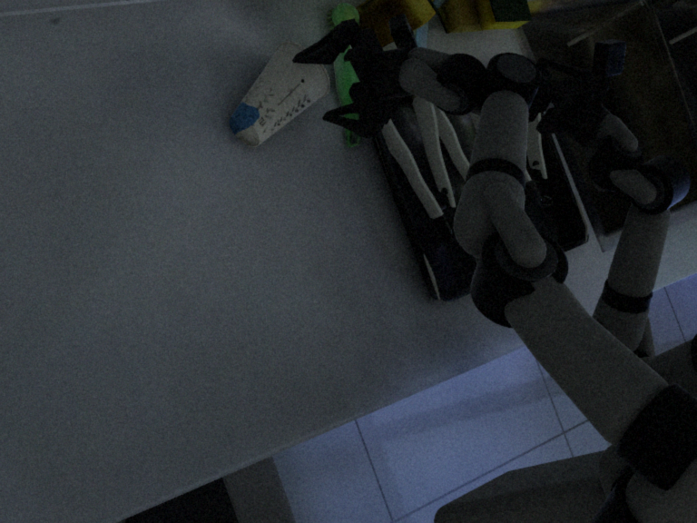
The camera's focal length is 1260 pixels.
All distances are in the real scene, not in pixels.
A straight line from point (210,182) to point (0,143) would be 0.27 metres long.
From the look of it, point (326,375) is 1.57 metres from the camera.
Relative to the camera, point (275,272) sits at a depth of 1.57 metres.
Ranking point (513,285) and point (528,179) by depth, the farther comes out as point (528,179).
In this image, the depth of point (0,143) is roughly 1.38 metres.
The distance between the camera and point (210,182) comes out to 1.55 metres.
The depth of point (457,429) is 2.81 metres.
